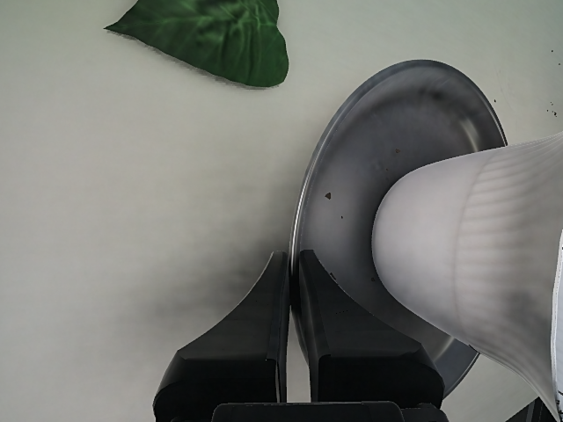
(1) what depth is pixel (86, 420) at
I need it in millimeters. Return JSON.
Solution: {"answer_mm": 144}
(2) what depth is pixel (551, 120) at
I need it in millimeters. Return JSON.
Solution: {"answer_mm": 393}
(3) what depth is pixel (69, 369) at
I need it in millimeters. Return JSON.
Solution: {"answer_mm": 139}
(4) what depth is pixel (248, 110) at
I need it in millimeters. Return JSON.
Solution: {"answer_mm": 173}
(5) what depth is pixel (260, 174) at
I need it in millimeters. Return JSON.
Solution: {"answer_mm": 181}
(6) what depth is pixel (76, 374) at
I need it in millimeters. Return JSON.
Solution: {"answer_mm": 140}
